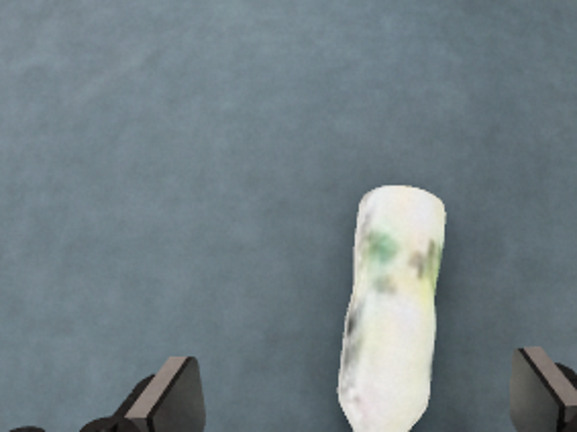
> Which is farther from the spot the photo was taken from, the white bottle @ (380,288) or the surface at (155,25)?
surface at (155,25)
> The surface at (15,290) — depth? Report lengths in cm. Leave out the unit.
26.9
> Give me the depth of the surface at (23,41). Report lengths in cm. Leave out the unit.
31.9
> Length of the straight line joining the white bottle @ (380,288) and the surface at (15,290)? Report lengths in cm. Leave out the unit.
18.9
